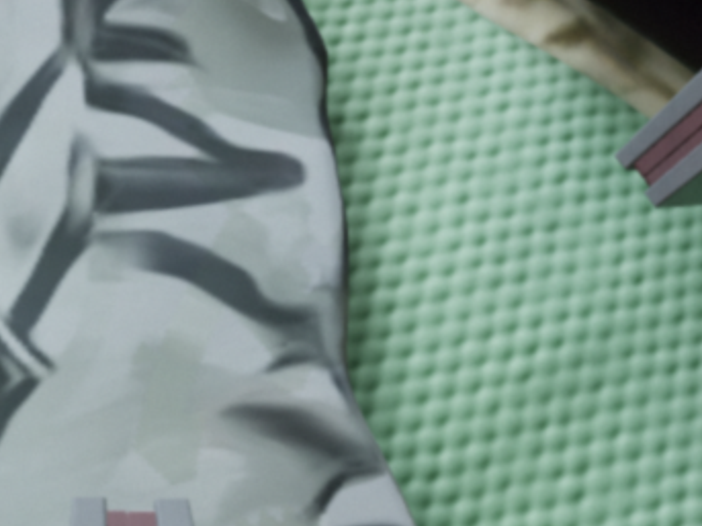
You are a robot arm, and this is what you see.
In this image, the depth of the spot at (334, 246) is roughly 0.29 m.
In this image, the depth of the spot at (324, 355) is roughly 0.27 m.
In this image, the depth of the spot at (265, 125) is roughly 0.29 m.
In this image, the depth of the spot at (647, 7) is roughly 0.34 m.
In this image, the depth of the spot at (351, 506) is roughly 0.26 m.
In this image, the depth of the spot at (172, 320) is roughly 0.26 m.
